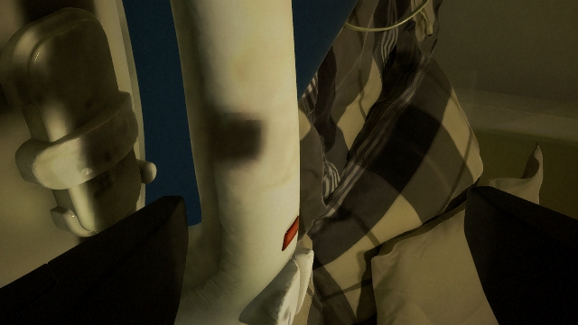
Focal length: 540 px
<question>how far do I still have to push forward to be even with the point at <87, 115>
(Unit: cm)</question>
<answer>approx. 6.4 centimetres</answer>
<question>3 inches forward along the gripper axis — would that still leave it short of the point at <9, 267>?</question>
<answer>no</answer>
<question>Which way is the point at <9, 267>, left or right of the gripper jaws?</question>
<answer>left</answer>
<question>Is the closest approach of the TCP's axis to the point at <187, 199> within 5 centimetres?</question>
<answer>no</answer>
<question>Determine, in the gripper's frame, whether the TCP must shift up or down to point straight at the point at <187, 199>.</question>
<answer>down</answer>
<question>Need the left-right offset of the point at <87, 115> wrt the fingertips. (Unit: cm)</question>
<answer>left 6.9 centimetres</answer>
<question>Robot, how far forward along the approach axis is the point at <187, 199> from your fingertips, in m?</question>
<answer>approx. 0.211 metres</answer>
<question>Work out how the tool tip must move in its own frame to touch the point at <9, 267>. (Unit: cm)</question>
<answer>left 9.9 centimetres; down 4.9 centimetres; forward 5.5 centimetres</answer>
